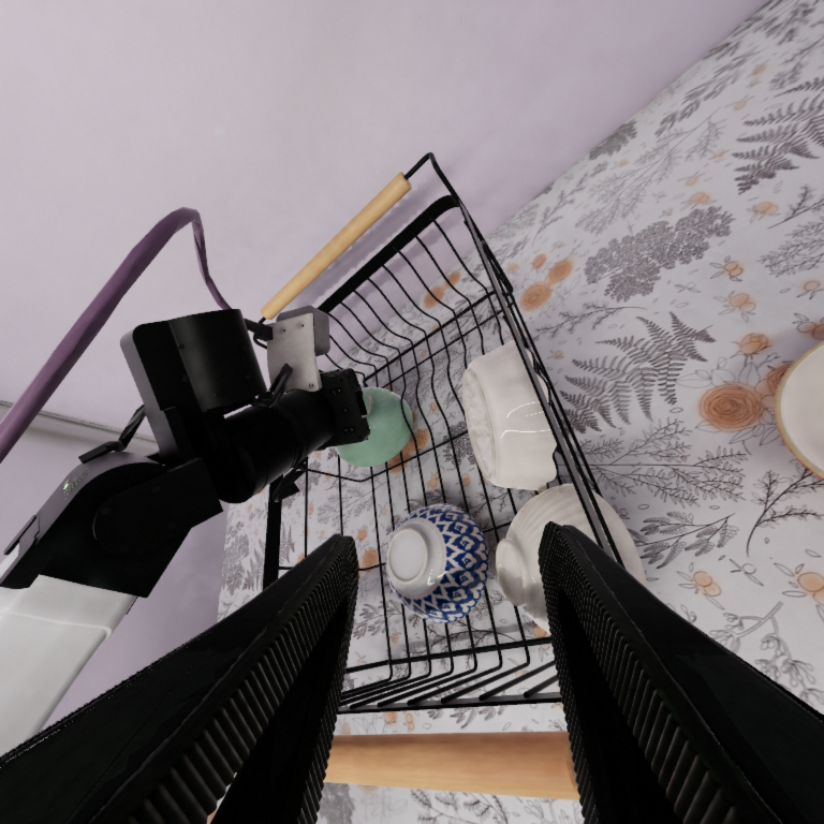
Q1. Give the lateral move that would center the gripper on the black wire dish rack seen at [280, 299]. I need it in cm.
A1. 21.0 left

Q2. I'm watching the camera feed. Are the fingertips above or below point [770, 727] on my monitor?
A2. Above

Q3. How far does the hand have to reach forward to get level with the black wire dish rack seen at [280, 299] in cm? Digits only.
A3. 39.7

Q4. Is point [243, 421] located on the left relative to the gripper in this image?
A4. Yes

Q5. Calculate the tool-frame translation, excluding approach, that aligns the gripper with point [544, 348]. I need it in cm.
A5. 11.8 right, then 3.0 down

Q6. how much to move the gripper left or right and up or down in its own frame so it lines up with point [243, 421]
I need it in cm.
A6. 13.7 left, then 3.5 down

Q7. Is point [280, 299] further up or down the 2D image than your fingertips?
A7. Up

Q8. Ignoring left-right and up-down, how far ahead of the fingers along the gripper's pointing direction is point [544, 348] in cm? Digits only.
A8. 35.7

